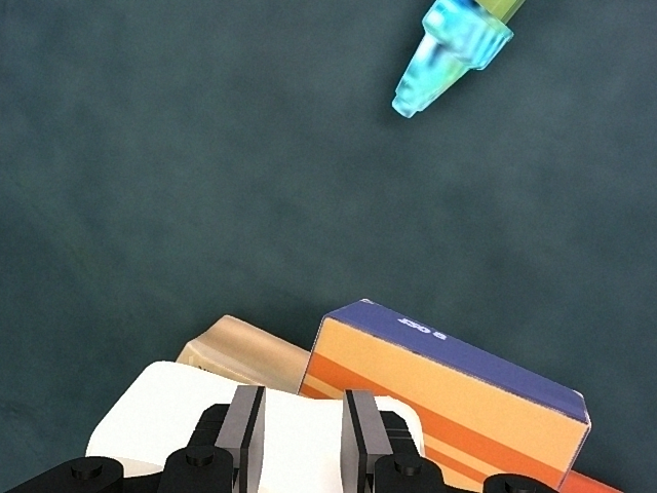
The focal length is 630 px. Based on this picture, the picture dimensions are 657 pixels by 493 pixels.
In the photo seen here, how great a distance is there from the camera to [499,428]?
0.669ft

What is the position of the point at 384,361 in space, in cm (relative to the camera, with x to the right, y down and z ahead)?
(1.9, 3.8, 21.1)

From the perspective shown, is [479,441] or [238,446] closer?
[238,446]

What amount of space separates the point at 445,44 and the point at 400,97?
2.7 cm

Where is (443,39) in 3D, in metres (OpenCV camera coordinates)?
(0.043, -0.076, 0.234)

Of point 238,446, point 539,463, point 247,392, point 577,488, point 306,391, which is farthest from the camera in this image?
point 577,488

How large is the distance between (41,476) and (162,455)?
0.052 metres

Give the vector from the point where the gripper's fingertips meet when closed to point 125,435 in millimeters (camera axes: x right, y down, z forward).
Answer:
(-45, 2, 6)

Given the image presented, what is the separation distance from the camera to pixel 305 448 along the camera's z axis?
165 millimetres

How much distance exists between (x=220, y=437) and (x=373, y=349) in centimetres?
9.5

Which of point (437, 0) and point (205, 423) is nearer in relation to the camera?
point (205, 423)

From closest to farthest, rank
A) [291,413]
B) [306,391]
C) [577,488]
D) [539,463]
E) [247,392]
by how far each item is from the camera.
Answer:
[247,392] → [291,413] → [539,463] → [306,391] → [577,488]

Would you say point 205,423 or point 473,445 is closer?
point 205,423

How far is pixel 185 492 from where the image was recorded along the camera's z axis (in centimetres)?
10.1

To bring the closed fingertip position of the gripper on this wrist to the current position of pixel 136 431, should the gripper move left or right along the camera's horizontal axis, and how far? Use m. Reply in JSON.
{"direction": "left", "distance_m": 0.043}

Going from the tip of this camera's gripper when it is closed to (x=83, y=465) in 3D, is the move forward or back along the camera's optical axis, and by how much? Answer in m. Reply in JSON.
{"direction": "back", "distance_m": 0.047}

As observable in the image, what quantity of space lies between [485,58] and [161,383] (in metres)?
0.164

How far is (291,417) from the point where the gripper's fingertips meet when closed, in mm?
28

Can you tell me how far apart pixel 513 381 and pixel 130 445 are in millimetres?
124

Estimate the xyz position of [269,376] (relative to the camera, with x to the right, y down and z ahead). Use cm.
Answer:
(-2.7, 5.8, 28.2)

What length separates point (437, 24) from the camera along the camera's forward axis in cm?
23.5

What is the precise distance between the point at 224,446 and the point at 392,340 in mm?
99

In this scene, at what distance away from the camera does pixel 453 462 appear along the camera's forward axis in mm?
212

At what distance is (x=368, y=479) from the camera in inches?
4.68

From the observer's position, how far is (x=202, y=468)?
10.9cm

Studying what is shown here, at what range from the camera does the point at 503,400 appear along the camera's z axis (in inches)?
7.93

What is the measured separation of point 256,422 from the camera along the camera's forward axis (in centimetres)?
13.3
